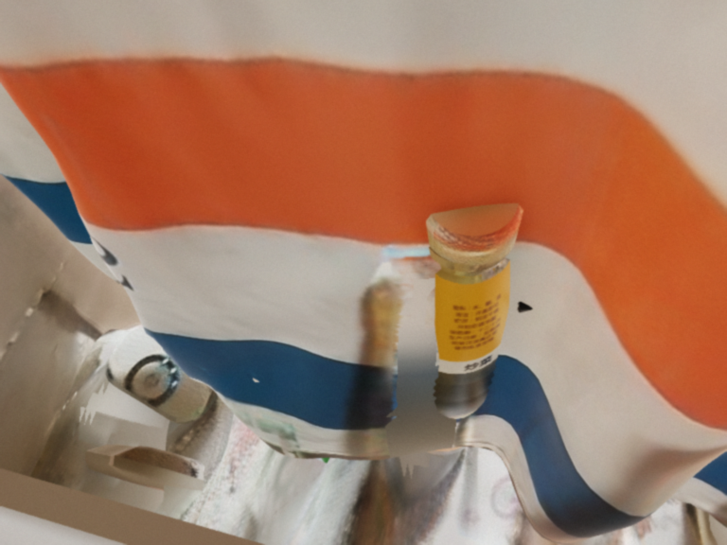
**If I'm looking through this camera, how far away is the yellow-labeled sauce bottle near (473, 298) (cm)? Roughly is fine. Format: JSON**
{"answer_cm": 21}

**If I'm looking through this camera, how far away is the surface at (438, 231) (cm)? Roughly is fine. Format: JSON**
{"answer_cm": 19}

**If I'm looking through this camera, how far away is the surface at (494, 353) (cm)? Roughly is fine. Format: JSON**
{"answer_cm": 26}

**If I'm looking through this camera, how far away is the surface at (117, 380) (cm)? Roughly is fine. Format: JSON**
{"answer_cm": 45}

